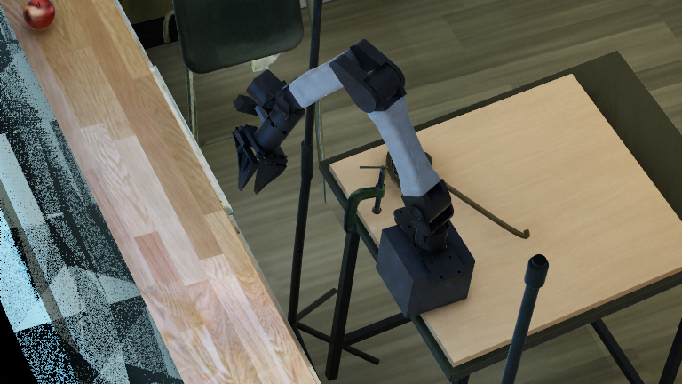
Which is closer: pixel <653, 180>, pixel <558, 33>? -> Pixel <653, 180>.
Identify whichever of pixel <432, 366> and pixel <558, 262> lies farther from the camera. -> Pixel <432, 366>.
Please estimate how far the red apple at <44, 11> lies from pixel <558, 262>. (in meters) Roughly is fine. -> Around 1.2 m.
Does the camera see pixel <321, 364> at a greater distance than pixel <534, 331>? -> Yes.
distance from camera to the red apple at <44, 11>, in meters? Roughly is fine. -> Around 4.6 m.
